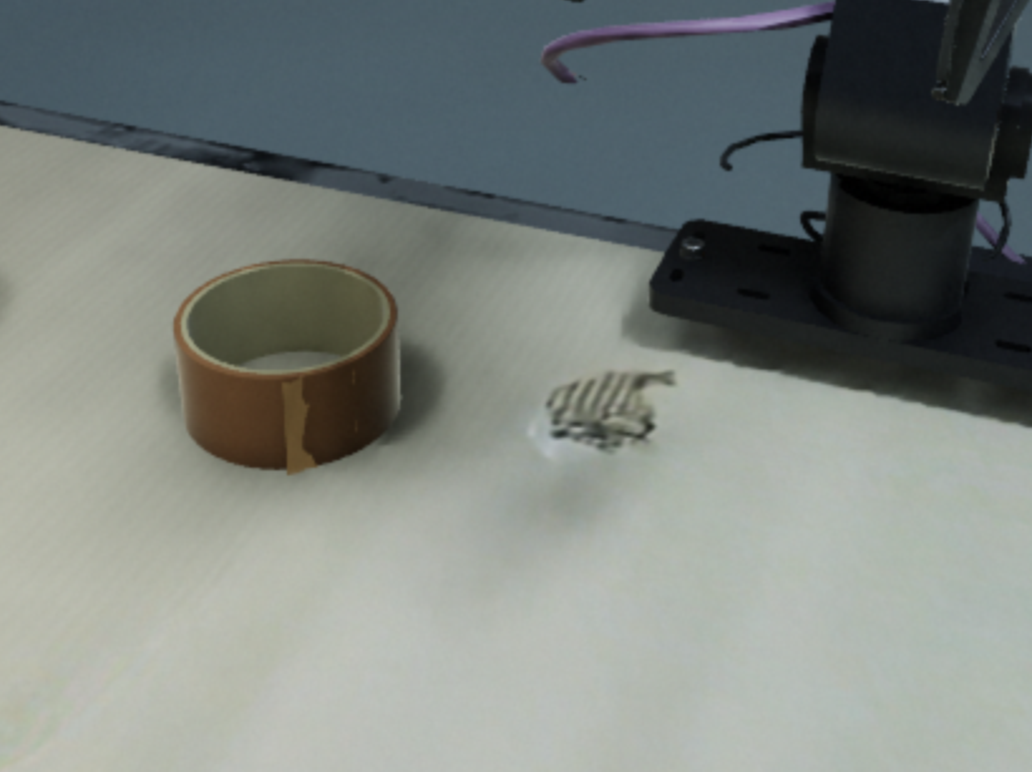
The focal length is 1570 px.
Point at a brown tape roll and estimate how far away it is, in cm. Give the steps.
Location: (255, 300)
Edge pixels: (178, 373), (400, 360)
Apparent size = √((400 − 178)² + (373 − 360)²) = 222 px
Actual size ≈ 8.4 cm
Distance from the camera = focal length × actual size / apparent size = 1570 × 8.4 / 222 = 59.4 cm
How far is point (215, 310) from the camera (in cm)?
64.2
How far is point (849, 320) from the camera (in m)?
0.650
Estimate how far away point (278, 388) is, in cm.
58.7
